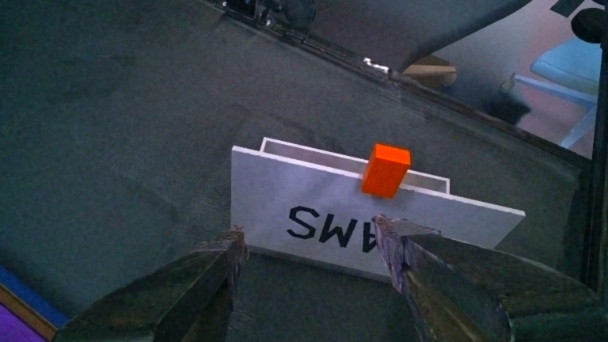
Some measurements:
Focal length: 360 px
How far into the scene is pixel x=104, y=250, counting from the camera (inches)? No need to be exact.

Roughly 11 in.

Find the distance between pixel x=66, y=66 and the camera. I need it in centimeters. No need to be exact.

Somewhere near 37 cm.

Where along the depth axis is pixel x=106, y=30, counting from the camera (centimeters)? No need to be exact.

Estimated at 39 cm.

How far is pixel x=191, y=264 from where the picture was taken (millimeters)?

The depth is 106 mm.

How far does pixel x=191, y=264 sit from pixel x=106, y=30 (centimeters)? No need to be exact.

Best guess: 39 cm.

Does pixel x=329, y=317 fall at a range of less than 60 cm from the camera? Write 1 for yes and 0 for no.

1

